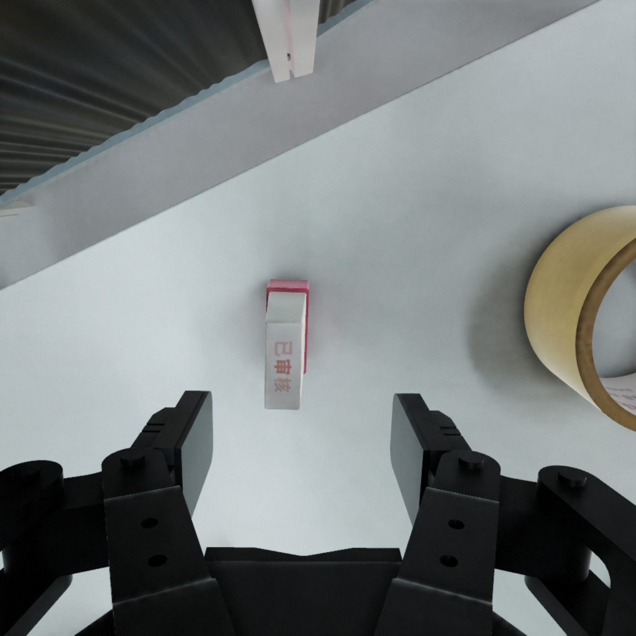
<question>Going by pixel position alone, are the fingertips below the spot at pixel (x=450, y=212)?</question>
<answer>yes</answer>
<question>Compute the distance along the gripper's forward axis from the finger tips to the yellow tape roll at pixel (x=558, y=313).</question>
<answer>6.5 centimetres</answer>
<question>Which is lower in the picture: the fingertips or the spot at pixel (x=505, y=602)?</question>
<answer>the spot at pixel (x=505, y=602)</answer>
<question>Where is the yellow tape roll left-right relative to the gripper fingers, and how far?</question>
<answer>10.1 centimetres right</answer>
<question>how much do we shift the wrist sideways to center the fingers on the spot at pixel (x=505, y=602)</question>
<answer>10.7 centimetres right</answer>
